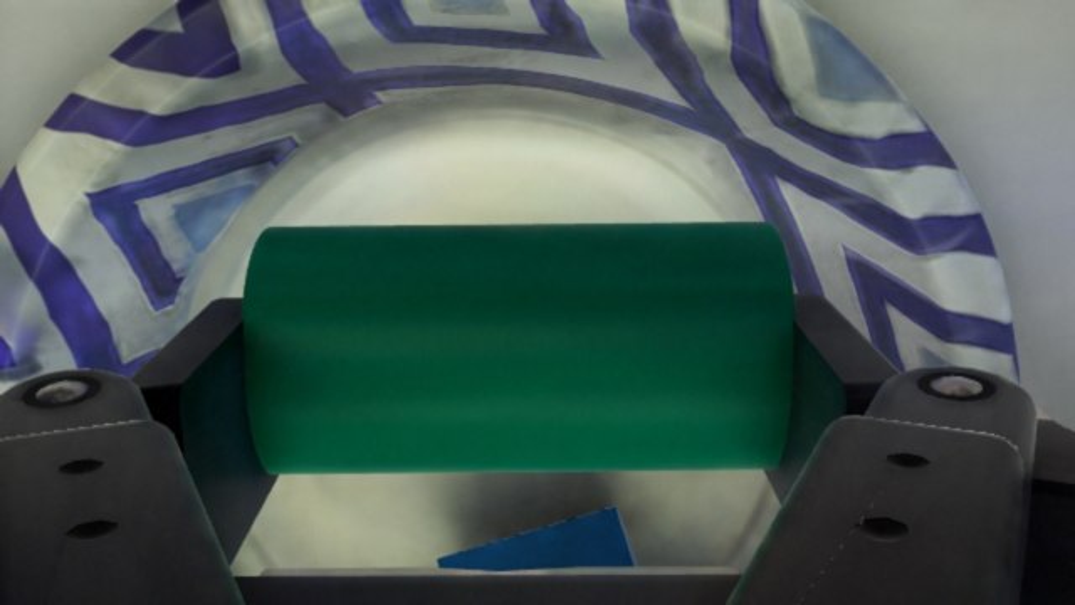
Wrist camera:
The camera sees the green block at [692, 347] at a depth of 12.6 cm.
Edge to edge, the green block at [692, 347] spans 2.8 cm.
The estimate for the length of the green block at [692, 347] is 5.9 cm.
